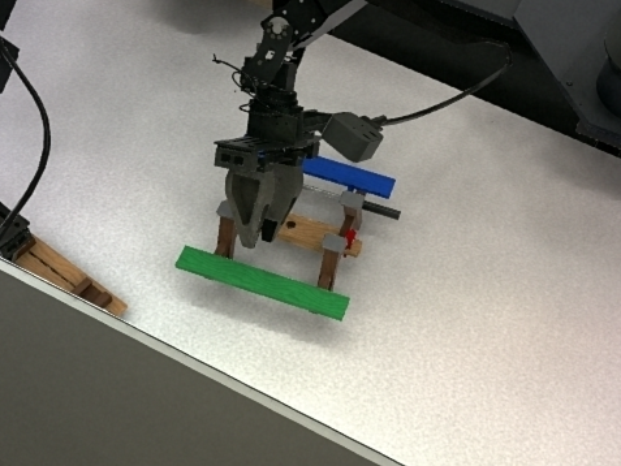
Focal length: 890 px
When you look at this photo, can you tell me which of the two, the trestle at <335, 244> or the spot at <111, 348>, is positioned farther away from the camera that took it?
My answer is the trestle at <335, 244>.
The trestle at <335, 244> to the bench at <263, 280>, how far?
~3.4 inches
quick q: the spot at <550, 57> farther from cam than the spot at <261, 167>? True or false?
True.
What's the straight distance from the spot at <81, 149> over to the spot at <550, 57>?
23.6 inches or so.
